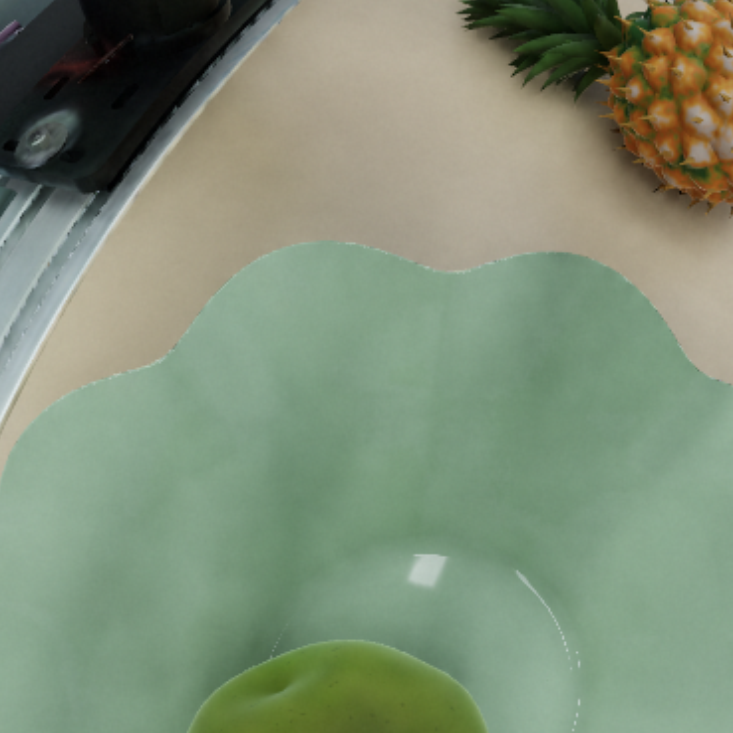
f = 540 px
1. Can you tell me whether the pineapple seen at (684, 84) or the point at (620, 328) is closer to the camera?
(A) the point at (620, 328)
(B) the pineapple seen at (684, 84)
(A) the point at (620, 328)
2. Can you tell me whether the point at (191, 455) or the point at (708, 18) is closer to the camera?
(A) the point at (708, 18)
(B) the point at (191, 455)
(B) the point at (191, 455)
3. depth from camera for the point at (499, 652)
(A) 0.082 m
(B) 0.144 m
(B) 0.144 m
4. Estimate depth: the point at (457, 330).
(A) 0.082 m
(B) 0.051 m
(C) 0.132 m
(C) 0.132 m
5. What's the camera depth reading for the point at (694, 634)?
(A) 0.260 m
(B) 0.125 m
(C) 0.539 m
(B) 0.125 m
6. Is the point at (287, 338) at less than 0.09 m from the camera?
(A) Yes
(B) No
(B) No
